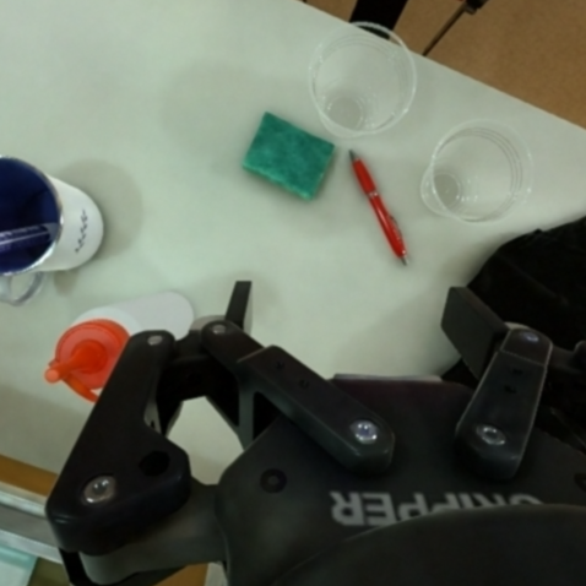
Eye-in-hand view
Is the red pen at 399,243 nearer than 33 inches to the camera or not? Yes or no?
Yes.

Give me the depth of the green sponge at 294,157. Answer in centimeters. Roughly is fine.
36

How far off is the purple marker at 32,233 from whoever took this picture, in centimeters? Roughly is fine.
33

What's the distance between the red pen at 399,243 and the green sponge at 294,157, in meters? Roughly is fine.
0.14

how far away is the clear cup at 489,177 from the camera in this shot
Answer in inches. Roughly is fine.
14

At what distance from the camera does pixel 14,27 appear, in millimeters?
349

